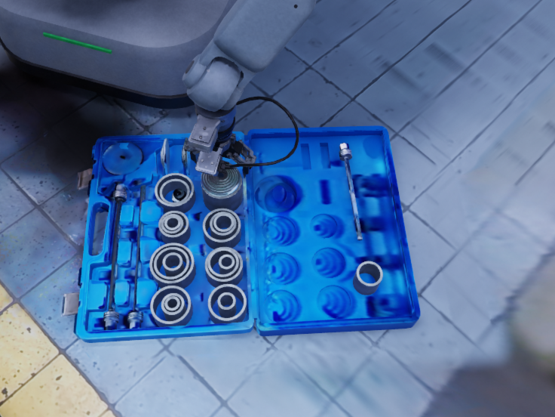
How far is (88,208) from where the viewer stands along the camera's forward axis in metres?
1.358

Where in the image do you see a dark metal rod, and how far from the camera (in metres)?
(142, 197), 1.397 metres

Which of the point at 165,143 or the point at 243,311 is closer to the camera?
the point at 243,311

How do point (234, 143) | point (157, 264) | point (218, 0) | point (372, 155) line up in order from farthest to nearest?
point (372, 155), point (218, 0), point (157, 264), point (234, 143)

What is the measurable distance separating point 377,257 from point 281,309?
9.52 inches

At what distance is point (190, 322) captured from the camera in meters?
1.274

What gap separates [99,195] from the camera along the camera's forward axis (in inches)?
54.13

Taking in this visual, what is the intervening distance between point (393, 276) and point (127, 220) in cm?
58.8

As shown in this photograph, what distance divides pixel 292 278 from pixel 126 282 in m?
0.344

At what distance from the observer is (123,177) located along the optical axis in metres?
1.409

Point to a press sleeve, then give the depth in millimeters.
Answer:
(160, 322), 1232 millimeters

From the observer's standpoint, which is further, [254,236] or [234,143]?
[254,236]

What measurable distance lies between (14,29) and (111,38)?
0.235 metres

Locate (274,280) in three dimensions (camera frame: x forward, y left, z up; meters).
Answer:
(1.332, 0.005, -0.154)

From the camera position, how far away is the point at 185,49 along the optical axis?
1350 mm

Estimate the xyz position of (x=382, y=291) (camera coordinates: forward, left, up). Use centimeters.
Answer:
(132.1, -22.6, -17.7)

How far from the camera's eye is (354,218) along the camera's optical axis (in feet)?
4.547

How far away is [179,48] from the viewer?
134.4cm

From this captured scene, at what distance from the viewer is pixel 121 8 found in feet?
4.432
